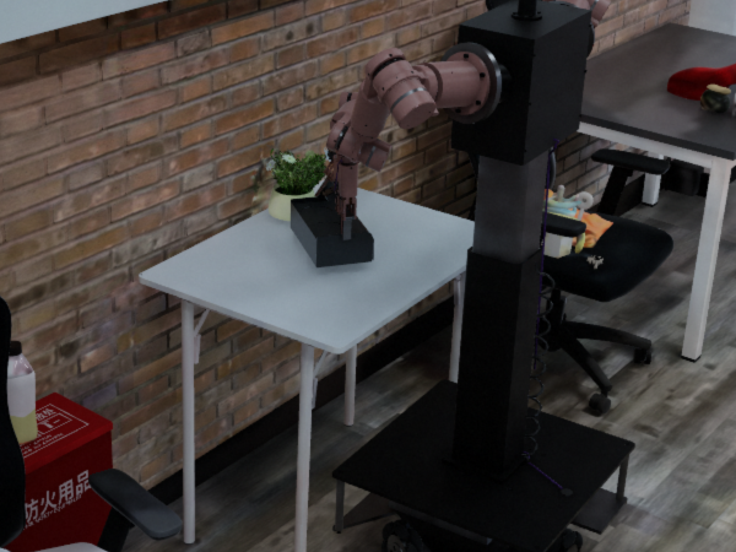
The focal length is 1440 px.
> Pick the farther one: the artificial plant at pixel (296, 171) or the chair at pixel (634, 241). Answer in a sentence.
That's the chair.
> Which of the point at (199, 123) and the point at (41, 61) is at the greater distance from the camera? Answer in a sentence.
The point at (199, 123) is further away.
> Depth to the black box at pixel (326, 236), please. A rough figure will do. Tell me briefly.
347 centimeters.
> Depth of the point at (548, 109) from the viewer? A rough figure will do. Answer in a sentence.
It's roughly 311 centimeters from the lens.
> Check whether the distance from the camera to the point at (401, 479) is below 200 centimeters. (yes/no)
No.
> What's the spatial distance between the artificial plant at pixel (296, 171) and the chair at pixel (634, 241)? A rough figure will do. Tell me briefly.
Roughly 129 centimeters.
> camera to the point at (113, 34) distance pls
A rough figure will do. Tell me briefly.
About 326 centimeters from the camera.
